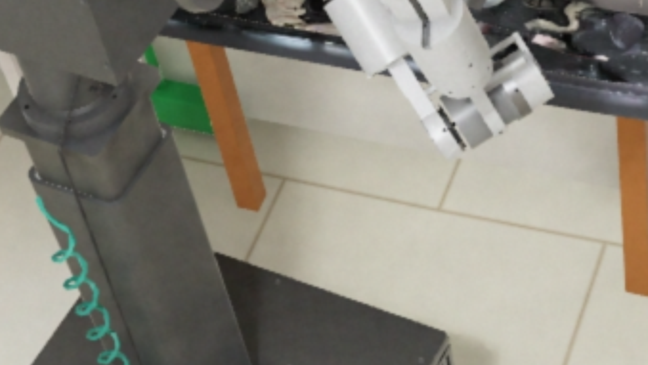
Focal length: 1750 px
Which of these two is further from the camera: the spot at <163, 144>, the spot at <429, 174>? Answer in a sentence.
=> Of the spot at <163, 144> and the spot at <429, 174>, the one with the larger depth is the spot at <429, 174>.
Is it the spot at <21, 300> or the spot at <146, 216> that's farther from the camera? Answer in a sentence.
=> Seen from the camera, of the spot at <21, 300> and the spot at <146, 216> the further one is the spot at <21, 300>.
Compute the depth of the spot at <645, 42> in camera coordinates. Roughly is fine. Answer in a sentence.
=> Relative to the camera, the spot at <645, 42> sits at a depth of 2.3 meters.
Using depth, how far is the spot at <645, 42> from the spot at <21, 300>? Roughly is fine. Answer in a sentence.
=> The spot at <645, 42> and the spot at <21, 300> are 1.5 meters apart.
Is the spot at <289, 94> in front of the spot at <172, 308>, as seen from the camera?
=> no
